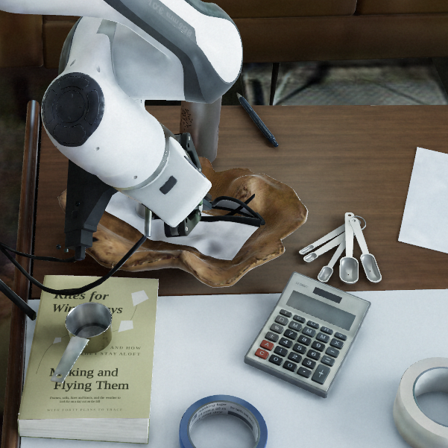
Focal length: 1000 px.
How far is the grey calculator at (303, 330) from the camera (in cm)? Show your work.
Real span ≈ 10.5 cm
Edge pixels: (269, 315), (350, 351)
Span in pixels = sqrt((350 - 269)^2 + (351 - 315)^2) = 89 px
Distance = focal length * real span / span in pixels = 1000 * 10.5 / 89 = 118.0 cm
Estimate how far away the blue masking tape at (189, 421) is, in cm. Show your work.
Real span ≈ 9.4 cm
Edge pixels: (179, 432), (266, 444)
Span in pixels = sqrt((266 - 179)^2 + (444 - 432)^2) = 88 px
Distance = focal length * real span / span in pixels = 1000 * 9.4 / 88 = 106.8 cm
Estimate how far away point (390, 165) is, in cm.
147.4
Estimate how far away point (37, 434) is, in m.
1.072
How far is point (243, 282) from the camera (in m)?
1.272
